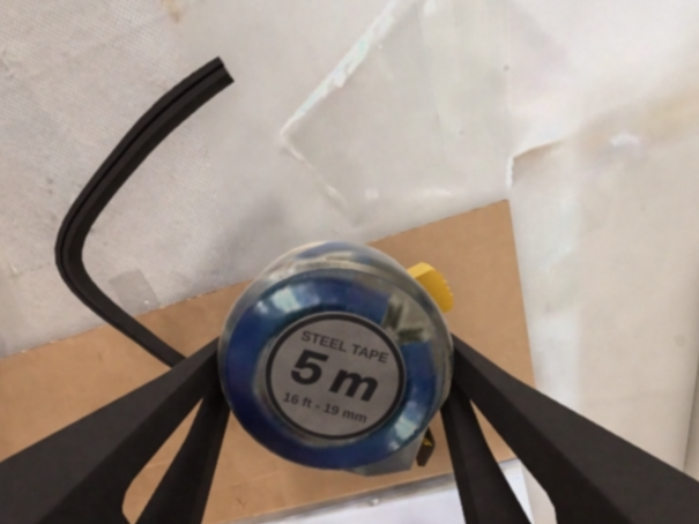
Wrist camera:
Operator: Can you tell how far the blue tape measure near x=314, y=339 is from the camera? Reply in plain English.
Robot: The blue tape measure near x=314, y=339 lies at roughly 8.5 cm from the camera.
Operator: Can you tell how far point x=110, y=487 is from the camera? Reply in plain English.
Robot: Point x=110, y=487 lies at roughly 5.0 cm from the camera.
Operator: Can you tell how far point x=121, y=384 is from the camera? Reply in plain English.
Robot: Point x=121, y=384 lies at roughly 16.2 cm from the camera.
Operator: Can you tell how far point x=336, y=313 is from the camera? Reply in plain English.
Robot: Point x=336, y=313 lies at roughly 8.4 cm from the camera.
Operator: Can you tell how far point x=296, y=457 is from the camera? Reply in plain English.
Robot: Point x=296, y=457 lies at roughly 9.2 cm from the camera.
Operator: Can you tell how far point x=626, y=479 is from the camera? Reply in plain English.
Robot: Point x=626, y=479 lies at roughly 4.9 cm from the camera.
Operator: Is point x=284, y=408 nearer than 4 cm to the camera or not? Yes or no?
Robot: no
